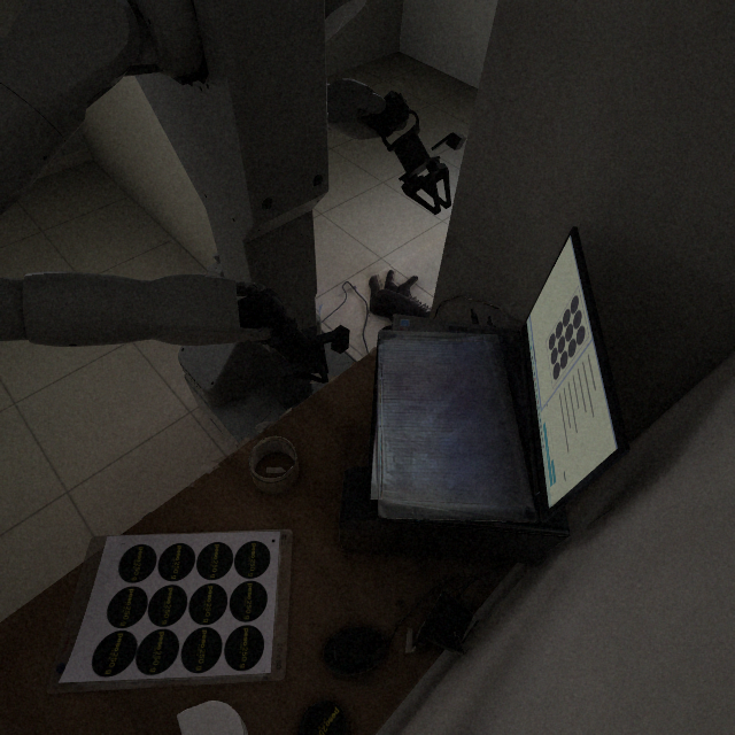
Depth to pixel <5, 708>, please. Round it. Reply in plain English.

Maybe 67 cm.

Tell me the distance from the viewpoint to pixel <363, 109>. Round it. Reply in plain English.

Close to 92 cm.

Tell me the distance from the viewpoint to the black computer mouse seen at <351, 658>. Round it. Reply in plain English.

About 69 cm.

